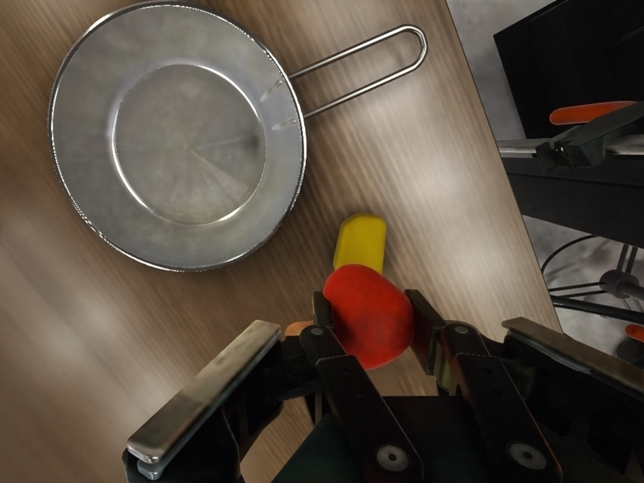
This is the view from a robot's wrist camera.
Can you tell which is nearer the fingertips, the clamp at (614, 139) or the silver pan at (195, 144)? silver pan
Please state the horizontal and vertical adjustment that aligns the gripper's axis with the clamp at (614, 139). 0.184 m to the right / 0.079 m up
